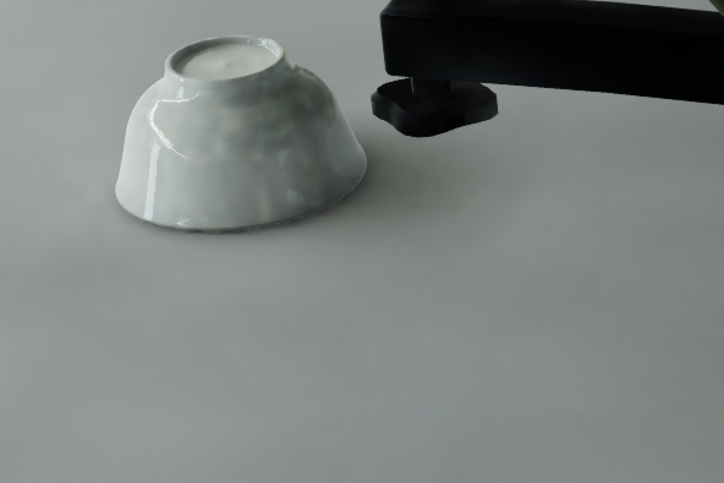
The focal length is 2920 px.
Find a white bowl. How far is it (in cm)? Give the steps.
Position in the image: (224, 105)
Endpoints: (126, 133), (353, 133)
Span in pixels = 353 - 126 = 227 px
Real span: about 11.2 cm
Distance from the camera = focal length * real span / span in pixels = 2920 * 11.2 / 227 = 144.1 cm
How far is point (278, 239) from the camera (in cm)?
139.5
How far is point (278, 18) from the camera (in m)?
1.663
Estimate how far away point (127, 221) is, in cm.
143.4
